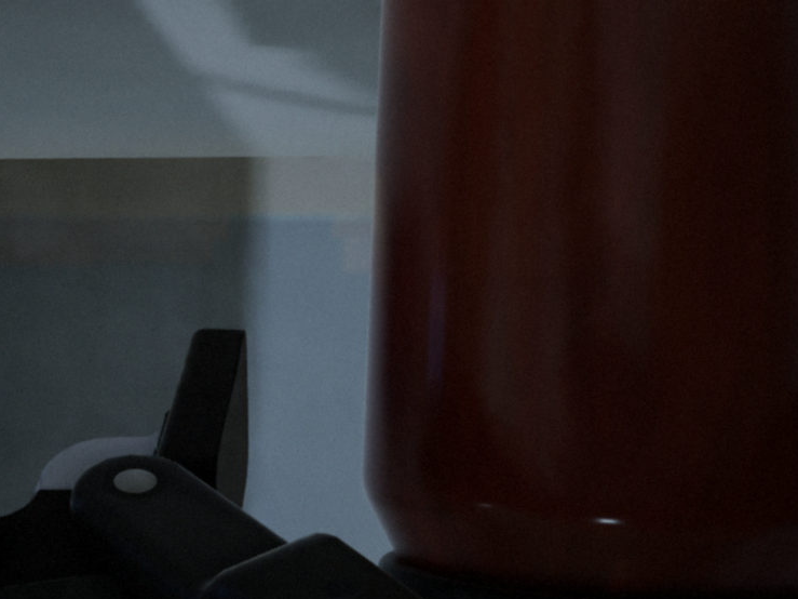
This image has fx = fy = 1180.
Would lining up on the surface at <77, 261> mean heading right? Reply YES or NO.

NO

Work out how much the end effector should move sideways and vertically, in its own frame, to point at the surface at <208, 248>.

left by 8.0 cm and down by 7.2 cm

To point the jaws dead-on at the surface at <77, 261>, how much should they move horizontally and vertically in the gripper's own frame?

left by 13.0 cm and down by 8.0 cm

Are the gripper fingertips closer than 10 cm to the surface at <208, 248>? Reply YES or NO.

NO

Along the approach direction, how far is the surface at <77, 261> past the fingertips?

around 25.1 cm

